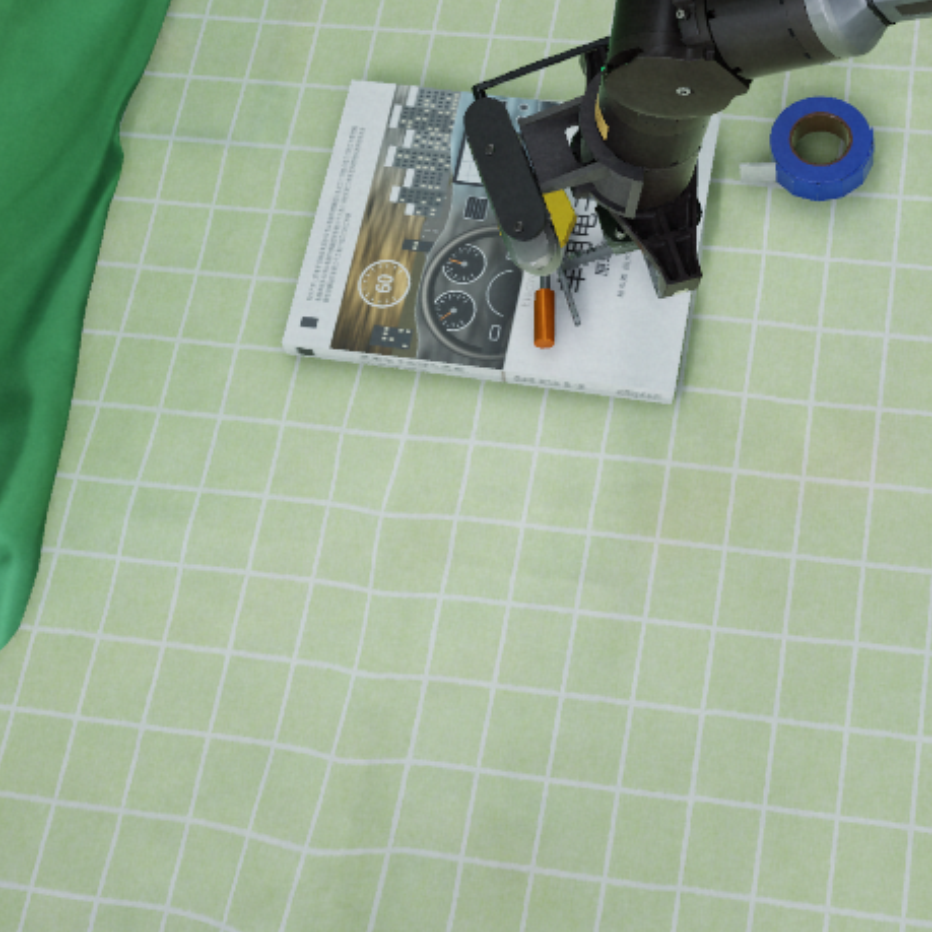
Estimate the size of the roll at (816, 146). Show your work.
Real span ≈ 6.5 cm
Opposite edges: (769, 134), (872, 162)
Span in pixels = √((872 - 769)² + (162 - 134)²) = 107 px
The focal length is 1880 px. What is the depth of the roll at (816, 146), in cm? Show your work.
Distance from the camera = focal length · real span / span in pixels = 1880 · 6.5 / 107 = 114.2 cm
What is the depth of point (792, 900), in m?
0.973
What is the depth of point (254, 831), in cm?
101.3
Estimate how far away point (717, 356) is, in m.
1.116
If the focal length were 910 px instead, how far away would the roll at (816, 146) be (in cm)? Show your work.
Distance from the camera = focal length · real span / span in pixels = 910 · 6.5 / 107 = 55.3 cm
